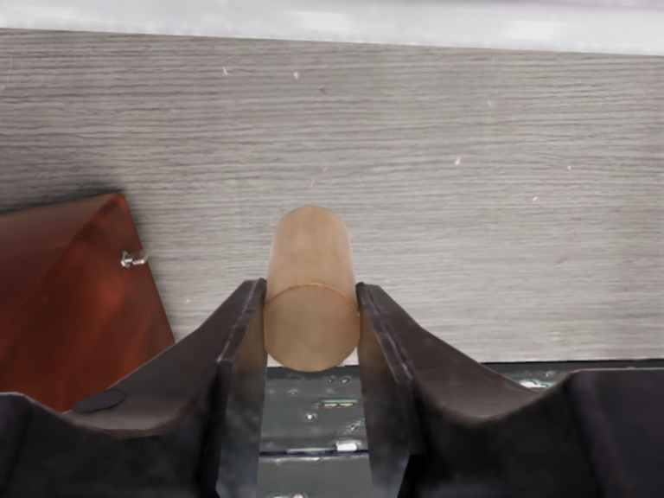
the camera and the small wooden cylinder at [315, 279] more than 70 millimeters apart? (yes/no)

Yes.

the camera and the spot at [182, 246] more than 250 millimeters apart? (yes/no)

Yes.

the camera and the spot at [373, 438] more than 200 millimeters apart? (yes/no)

No.

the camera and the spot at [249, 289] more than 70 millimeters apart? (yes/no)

Yes.

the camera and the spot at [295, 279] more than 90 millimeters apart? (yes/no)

Yes.

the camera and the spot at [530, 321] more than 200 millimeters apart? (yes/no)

Yes.

